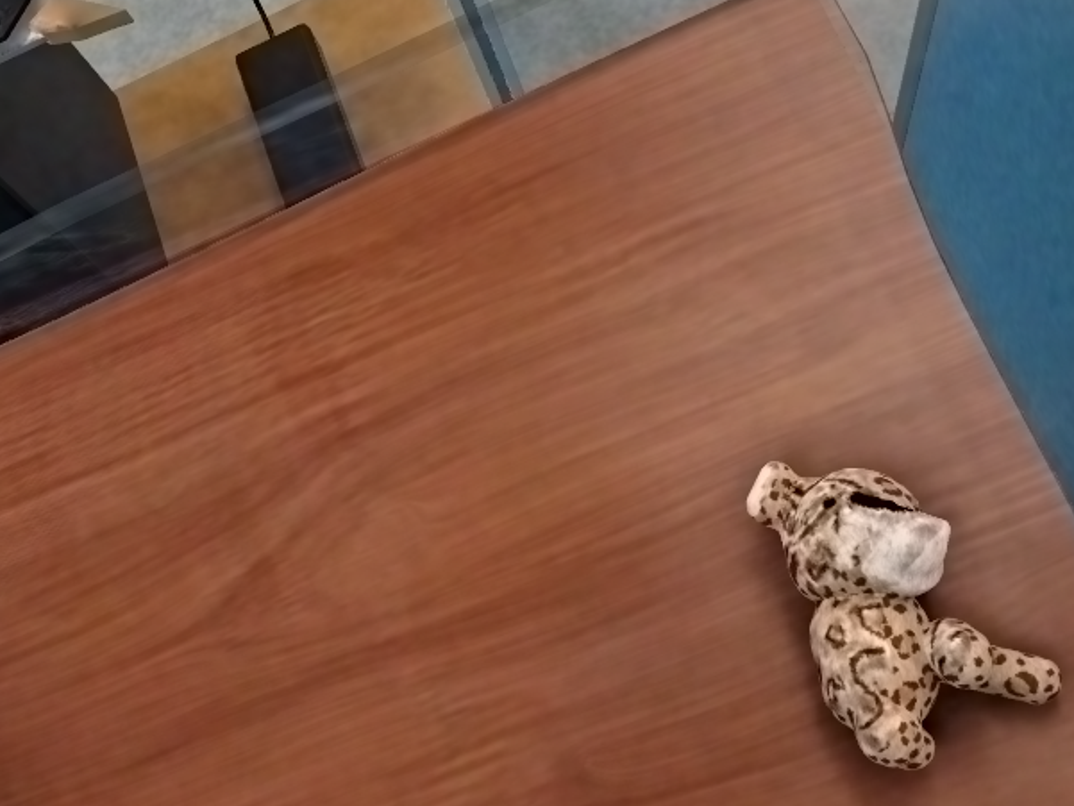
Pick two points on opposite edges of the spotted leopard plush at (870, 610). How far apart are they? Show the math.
Real size ≈ 3.9 cm
Opposite edges: (813, 655), (945, 554)
Size in the image = sqrt((945 - 813)^2 + (655 - 554)^2) = 166 px
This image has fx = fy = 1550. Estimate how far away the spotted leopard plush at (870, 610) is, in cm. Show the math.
Distance from the camera = focal length * real size / size in the image = 1550 * 3.9 / 166 = 36.4 cm
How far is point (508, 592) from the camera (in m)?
0.414
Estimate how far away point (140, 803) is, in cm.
42.6
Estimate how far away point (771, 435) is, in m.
0.406
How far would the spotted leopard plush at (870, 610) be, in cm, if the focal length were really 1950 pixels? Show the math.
Distance from the camera = focal length * real size / size in the image = 1950 * 3.9 / 166 = 45.8 cm
